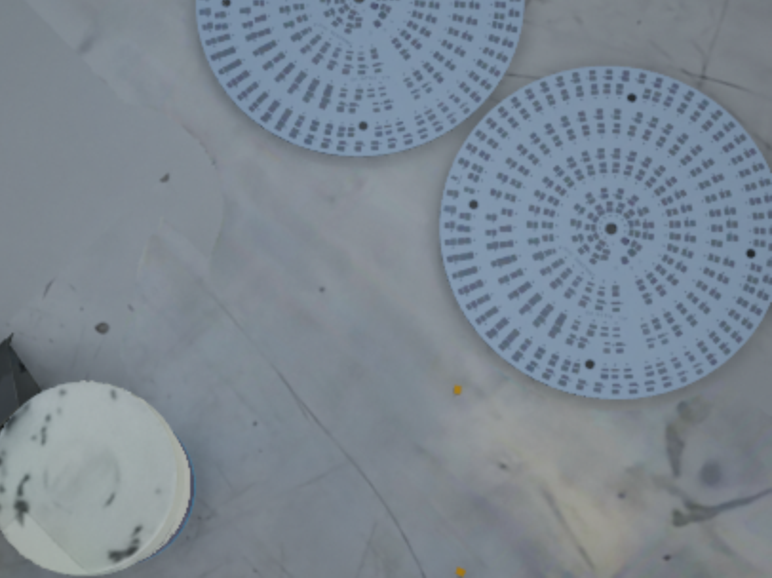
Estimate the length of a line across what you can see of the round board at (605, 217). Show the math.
True span: about 12.7 cm
Opposite edges: (605, 67), (605, 398)
Apparent span = 398 - 67 = 331 px
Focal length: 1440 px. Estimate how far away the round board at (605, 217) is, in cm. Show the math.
Depth = focal length * true span / apparent span = 1440 * 12.7 / 331 = 55.3 cm
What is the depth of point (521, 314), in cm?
53.8
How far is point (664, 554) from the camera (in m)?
0.521
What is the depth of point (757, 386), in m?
0.531
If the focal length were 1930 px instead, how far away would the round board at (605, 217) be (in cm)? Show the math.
Depth = focal length * true span / apparent span = 1930 * 12.7 / 331 = 74.1 cm
